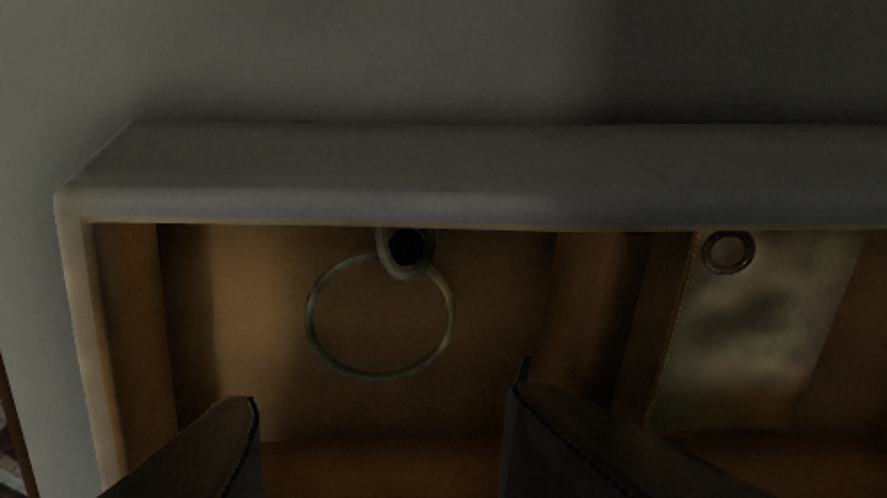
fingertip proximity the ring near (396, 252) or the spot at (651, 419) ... the ring near (396, 252)
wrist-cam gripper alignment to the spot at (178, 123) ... left 2.2 cm; up 2.7 cm
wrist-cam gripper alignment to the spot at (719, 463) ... right 4.4 cm; down 1.5 cm
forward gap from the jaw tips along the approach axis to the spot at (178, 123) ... 2.0 cm
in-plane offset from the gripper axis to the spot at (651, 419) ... right 3.6 cm; down 1.0 cm
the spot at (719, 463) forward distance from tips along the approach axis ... 1.4 cm
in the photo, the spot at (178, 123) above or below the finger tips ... above
